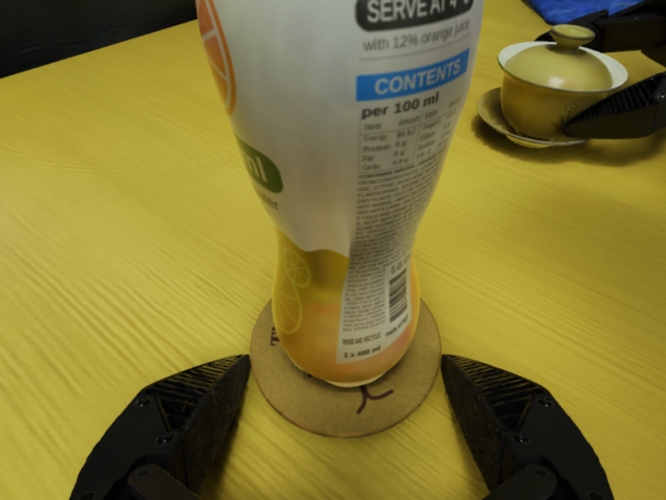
Are the camera and pixel (524, 170) separated by more than 10 cm? Answer: yes
how far away is the water bottle at (326, 97) from the camera in this shot
[cm] Answer: 8.0 cm
How far is pixel (543, 423) from where the picture was taken, in cm? Answer: 12.7 cm
Kindly provide the distance between pixel (322, 190) and pixel (524, 170). [cm] Answer: 25.9 cm
Depth comparison between pixel (170, 358) and pixel (322, 190): which is farther? Answer: pixel (170, 358)
Depth estimate for pixel (485, 298), please. [cm] Answer: 22.4 cm
Quick one: depth of pixel (537, 76), in cm? Answer: 28.0 cm
